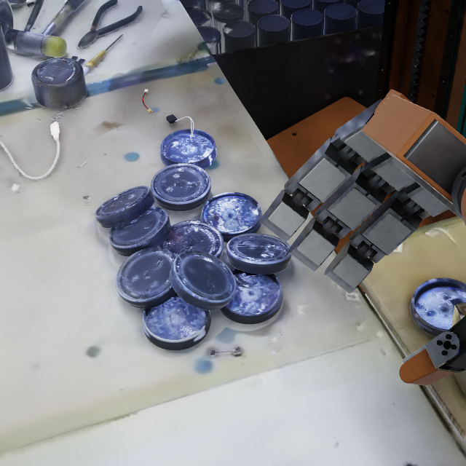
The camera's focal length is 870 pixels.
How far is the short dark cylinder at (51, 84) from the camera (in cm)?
105.4
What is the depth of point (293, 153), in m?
1.650
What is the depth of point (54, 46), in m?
1.125
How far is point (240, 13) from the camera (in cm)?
169.3
